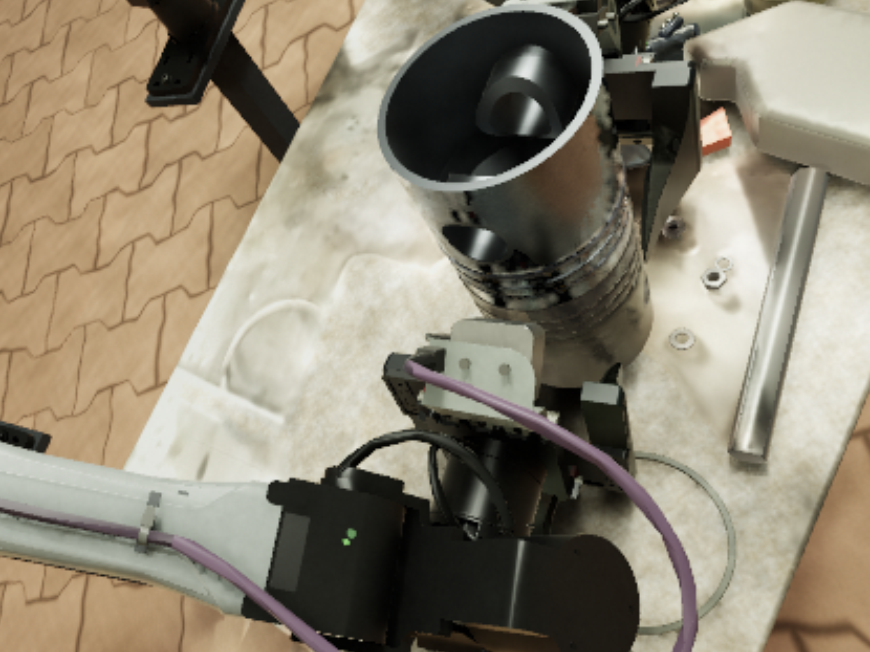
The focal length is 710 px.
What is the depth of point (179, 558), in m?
0.323
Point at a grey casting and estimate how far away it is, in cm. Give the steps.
Location: (839, 57)
Edge pixels: (779, 156), (810, 2)
Span in the image = √((810 − 779)² + (156 − 2)²) = 157 px
Physical span ≈ 10.7 cm
Distance from the camera = focal length × physical span ÷ span in the image = 710 × 10.7 ÷ 157 = 48.4 cm
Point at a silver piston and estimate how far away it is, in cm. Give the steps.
Location: (552, 231)
Edge pixels: (472, 14), (534, 309)
Span in the image = √((534 − 472)² + (309 − 14)²) = 301 px
Physical span ≈ 15.4 cm
Distance from the camera = focal length × physical span ÷ span in the image = 710 × 15.4 ÷ 301 = 36.3 cm
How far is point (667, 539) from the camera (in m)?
0.270
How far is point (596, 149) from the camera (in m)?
0.317
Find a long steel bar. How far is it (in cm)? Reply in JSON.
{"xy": [793, 271], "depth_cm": 44.8}
